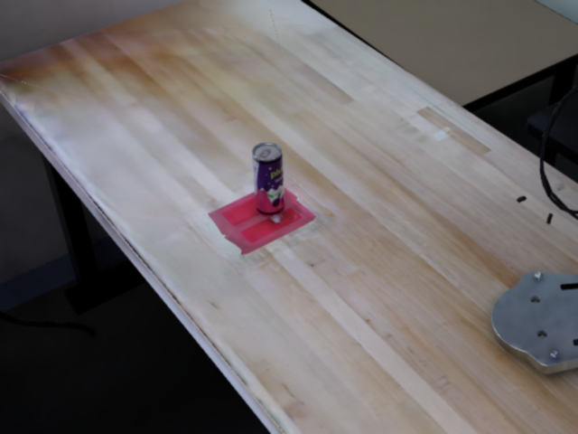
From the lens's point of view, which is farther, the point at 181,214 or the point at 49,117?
the point at 49,117

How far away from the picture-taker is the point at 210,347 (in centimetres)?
136.3

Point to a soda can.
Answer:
[274, 186]

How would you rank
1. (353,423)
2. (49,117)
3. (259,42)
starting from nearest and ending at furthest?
(353,423) → (49,117) → (259,42)

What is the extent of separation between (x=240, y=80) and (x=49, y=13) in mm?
485

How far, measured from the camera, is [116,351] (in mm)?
2294

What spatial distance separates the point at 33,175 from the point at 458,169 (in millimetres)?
1127

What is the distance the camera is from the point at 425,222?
1.549 metres

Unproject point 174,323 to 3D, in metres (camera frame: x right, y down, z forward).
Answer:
(-0.310, 0.288, 2.360)

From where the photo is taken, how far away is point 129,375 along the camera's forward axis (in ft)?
7.329

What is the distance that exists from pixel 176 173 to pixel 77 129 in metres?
0.265

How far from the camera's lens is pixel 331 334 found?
136.6 cm

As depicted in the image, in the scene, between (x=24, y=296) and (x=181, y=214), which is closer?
(x=181, y=214)

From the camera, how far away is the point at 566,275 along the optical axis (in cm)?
138.7

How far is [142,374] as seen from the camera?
2.235 metres

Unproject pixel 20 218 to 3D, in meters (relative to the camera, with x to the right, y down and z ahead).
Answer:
(-0.702, 0.004, 2.272)

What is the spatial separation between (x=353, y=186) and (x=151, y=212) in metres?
0.378

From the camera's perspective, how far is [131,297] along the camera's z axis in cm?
243.4
